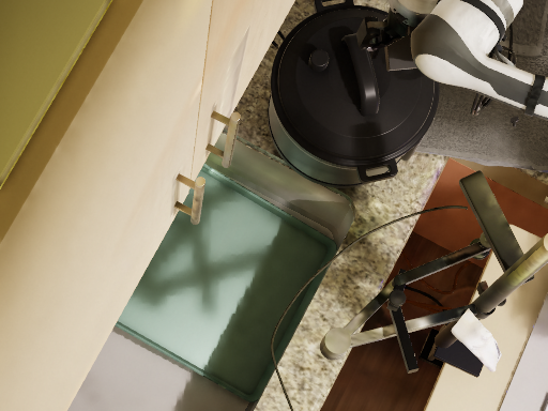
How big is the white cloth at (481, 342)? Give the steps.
True span: about 8.3 cm
Edges: (459, 320), (498, 359)
Apparent span = sqrt((498 - 459)^2 + (359 - 320)^2) = 55 px
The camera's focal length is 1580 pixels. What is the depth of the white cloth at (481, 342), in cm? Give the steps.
Distance = focal length * true span / apparent span = 1580 * 8.3 / 55 = 238.4 cm
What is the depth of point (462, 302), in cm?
360.2
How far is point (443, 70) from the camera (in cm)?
211.4
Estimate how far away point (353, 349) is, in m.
3.554
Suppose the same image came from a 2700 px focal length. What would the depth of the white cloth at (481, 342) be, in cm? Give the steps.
Distance = focal length * true span / apparent span = 2700 * 8.3 / 55 = 407.5 cm
